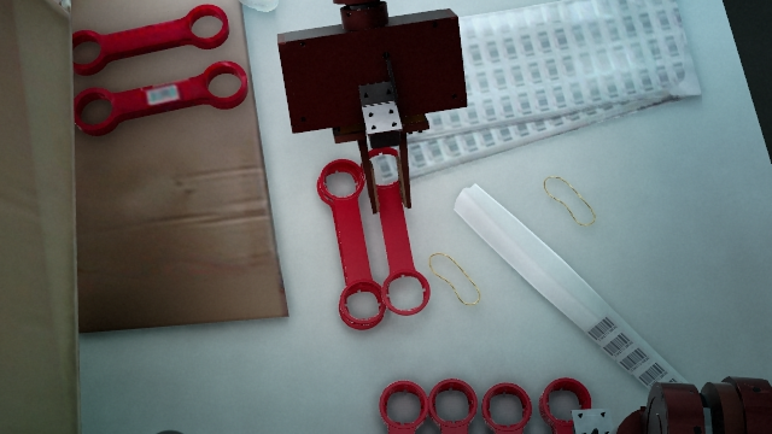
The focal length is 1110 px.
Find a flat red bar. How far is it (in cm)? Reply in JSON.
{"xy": [396, 265], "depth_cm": 91.3}
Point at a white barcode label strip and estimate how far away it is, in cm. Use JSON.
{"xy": [516, 238], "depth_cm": 95.2}
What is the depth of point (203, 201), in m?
0.964
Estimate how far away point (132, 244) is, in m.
0.951
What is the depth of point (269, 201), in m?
0.964
